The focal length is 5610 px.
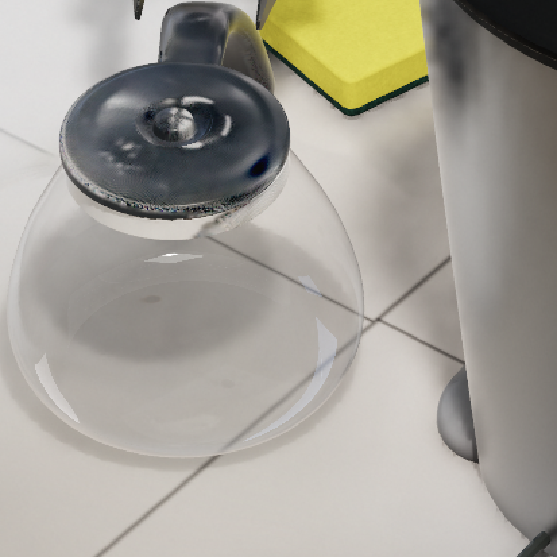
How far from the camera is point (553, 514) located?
230.0 cm

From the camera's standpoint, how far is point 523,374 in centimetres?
225.7

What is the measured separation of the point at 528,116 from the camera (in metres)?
2.152

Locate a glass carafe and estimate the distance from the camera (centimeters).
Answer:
(194, 176), 230.5 centimeters

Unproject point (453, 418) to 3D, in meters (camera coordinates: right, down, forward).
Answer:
(0.074, 0.059, 2.370)

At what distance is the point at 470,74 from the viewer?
217.2cm

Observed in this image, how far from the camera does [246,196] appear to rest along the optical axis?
7.563ft

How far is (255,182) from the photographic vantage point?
230.7 cm

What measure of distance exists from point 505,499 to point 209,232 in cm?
16.6

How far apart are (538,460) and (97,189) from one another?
0.697 ft

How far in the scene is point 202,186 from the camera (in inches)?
90.60

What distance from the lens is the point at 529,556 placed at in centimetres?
230.5

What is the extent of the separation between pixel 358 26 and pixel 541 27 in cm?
44.4

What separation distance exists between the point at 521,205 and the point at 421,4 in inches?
3.53

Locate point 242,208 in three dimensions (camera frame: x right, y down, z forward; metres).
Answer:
(-0.015, -0.029, 2.309)
